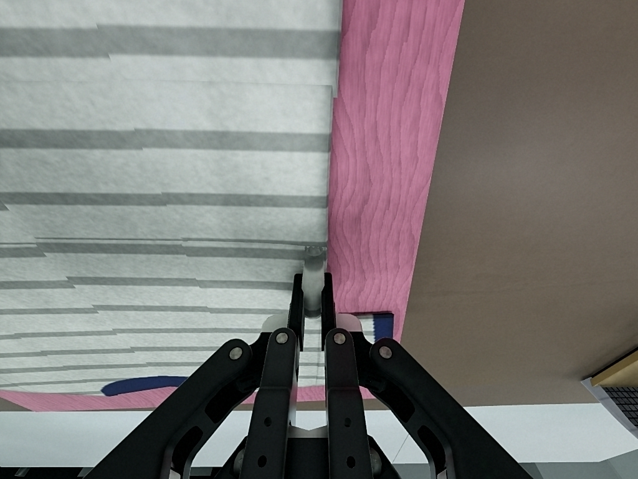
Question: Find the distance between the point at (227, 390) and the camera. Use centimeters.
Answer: 10.3 centimeters

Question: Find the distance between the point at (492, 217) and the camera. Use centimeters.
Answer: 23.0 centimeters

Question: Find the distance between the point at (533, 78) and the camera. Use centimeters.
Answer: 16.2 centimeters

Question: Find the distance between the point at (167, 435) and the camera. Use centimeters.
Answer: 7.3 centimeters

